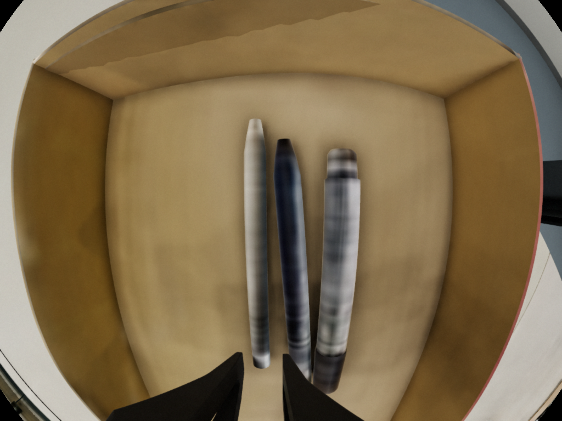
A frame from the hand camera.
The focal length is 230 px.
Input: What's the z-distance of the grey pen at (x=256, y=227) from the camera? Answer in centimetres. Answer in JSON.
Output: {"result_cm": 10.7}
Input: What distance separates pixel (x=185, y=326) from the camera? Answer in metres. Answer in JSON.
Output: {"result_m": 0.123}
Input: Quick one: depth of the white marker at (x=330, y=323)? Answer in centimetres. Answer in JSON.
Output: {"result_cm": 10.5}
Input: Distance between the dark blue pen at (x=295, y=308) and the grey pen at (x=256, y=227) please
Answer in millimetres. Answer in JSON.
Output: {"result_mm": 46}
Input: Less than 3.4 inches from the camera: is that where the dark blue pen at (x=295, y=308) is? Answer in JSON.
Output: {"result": false}
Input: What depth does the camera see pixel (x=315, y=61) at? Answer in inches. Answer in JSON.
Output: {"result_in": 3.8}
